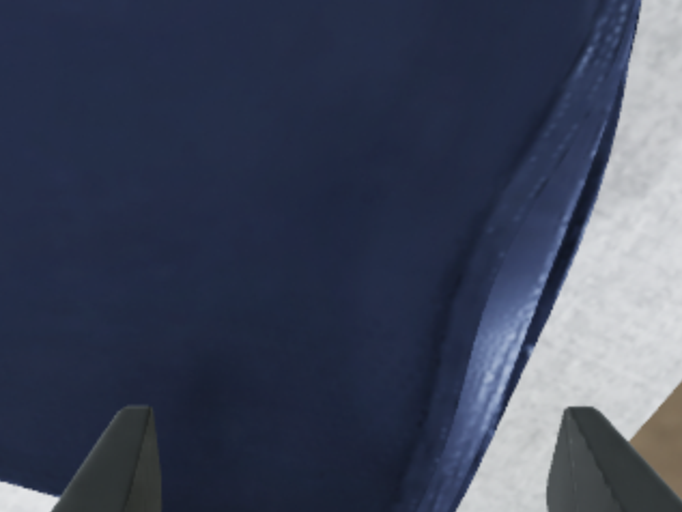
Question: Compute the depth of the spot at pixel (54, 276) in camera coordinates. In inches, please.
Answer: 5.5 in

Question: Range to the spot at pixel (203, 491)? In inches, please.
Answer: 6.1 in

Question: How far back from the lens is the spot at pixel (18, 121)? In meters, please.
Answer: 0.129 m

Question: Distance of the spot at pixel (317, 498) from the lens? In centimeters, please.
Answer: 15.6 cm

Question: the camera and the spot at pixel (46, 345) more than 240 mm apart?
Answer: no

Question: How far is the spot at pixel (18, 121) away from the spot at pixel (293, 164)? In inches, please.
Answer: 1.2 in

